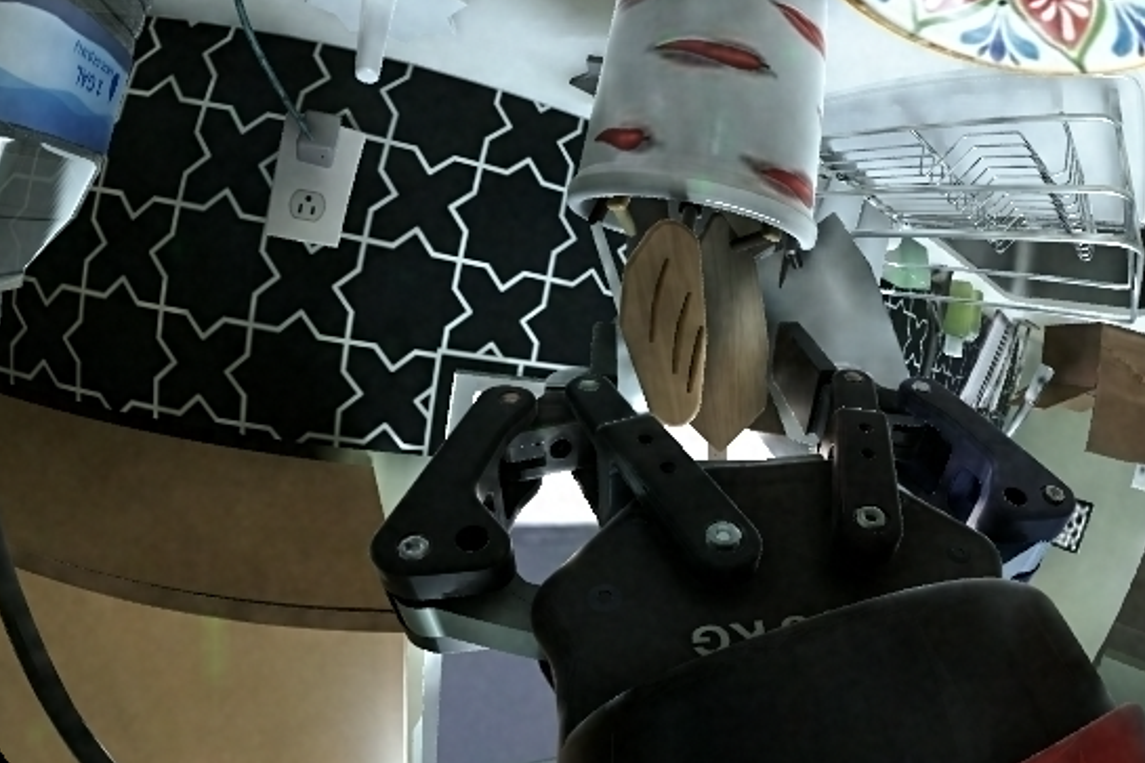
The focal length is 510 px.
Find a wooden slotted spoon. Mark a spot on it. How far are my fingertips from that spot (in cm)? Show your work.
Where the fingertips would meet: pixel (692, 348), depth ~ 16.9 cm
Wooden slotted spoon: pixel (667, 310), depth ~ 19.3 cm
Forward = object depth - fingertip depth = 19.3 - 16.9 = 2.4 cm
Right of the fingertips ~ -0.6 cm
Down from the fingertips ~ -1.3 cm
Straight-line distance = sqrt(forward**2 + right**2 + down**2) = sqrt(2.4**2 + (-0.6)**2 + (-1.3)**2) = 2.8 cm
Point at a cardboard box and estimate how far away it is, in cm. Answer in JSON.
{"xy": [1137, 408], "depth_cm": 77.4}
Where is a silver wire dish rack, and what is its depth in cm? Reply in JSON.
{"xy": [1051, 236], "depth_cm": 23.1}
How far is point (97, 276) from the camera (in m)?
0.343
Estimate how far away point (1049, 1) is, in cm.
16.6
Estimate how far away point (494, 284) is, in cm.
55.9
